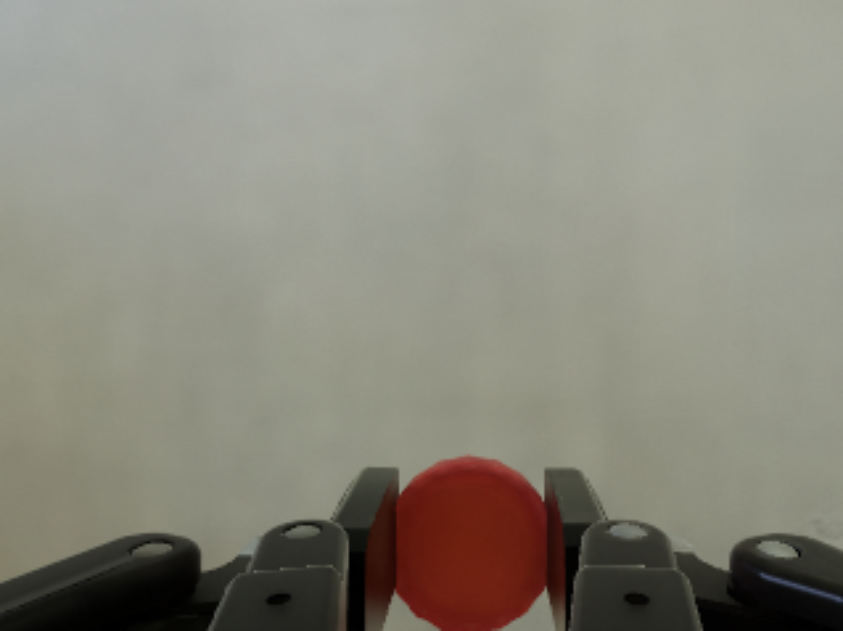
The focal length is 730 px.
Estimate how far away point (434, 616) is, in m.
0.14
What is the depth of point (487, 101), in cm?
29.1
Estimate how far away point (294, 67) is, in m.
0.30
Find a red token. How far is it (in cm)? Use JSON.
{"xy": [442, 537], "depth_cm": 13.9}
